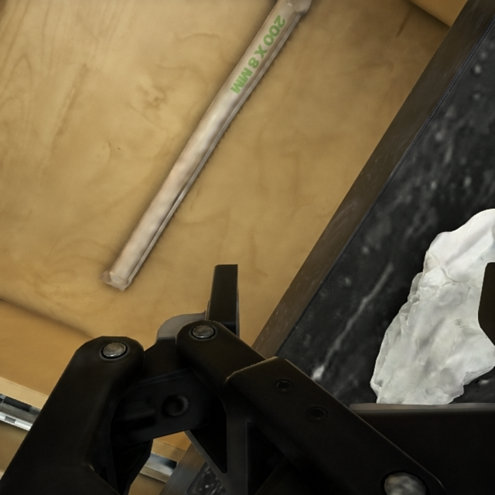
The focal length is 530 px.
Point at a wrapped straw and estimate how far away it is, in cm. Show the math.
Pixel: (156, 216)
Edge pixels: (193, 132), (214, 146)
Apparent span = sqrt((214 - 193)^2 + (146 - 132)^2) = 25 px
Real span ≈ 1.8 cm
Distance from the camera = focal length * real span / apparent span = 530 * 1.8 / 25 = 38.2 cm
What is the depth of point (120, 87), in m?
0.356
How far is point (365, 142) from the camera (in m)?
0.375
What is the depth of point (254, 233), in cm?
39.9
